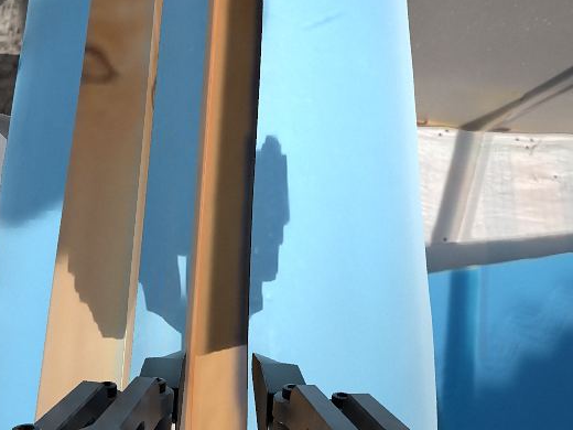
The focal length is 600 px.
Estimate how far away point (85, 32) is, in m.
0.31
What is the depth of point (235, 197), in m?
0.22
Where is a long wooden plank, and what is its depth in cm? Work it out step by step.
Pixel: (88, 308)
Edge pixels: (64, 201), (144, 211)
Size in the image = sqrt((144 - 64)^2 + (211 - 201)^2) = 81 px
Physical size ≈ 3.3 cm
Depth = focal length * physical size / size in the image = 600 * 3.3 / 81 = 24.4 cm
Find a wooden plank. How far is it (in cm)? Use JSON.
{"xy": [214, 203], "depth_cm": 21.6}
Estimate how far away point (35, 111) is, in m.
0.31
